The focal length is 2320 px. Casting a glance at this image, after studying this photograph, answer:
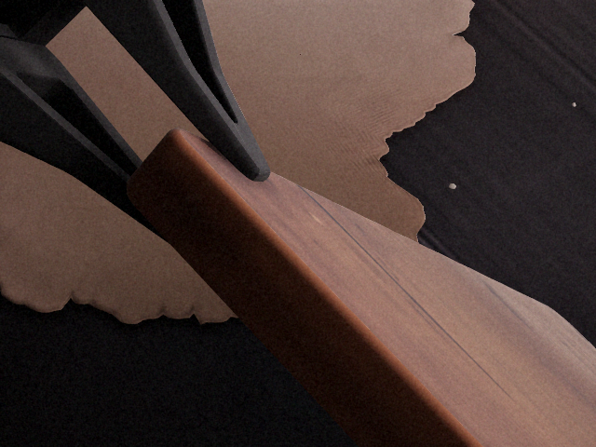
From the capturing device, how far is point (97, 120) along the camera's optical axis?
605 millimetres

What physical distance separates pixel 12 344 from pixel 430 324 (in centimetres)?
23.4

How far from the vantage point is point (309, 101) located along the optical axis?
855 millimetres

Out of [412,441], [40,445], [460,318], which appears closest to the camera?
[412,441]

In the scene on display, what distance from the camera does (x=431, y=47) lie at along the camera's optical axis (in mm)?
877

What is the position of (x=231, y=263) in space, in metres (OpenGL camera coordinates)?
(-0.016, -0.009, -0.541)

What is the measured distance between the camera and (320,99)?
33.71 inches

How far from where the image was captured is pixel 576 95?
86.9cm

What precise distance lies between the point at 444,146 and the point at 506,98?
3.5cm

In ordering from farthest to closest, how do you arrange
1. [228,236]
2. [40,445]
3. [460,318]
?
[40,445], [460,318], [228,236]

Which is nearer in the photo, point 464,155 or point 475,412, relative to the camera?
point 475,412

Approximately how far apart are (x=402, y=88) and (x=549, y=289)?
0.10 meters

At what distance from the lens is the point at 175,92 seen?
1.861ft

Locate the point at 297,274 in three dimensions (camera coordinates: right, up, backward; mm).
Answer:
(0, -12, -532)

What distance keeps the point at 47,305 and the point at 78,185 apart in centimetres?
5.4

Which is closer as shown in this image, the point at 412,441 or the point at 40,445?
the point at 412,441

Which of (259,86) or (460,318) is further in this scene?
(259,86)

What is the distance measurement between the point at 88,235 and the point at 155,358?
0.06 meters

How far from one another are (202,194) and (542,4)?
1.238 feet

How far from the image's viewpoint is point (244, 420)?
0.77 meters

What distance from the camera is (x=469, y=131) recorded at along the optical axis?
0.85 m

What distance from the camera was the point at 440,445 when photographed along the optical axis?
50.7cm

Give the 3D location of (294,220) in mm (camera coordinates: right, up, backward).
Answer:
(-1, 1, -571)
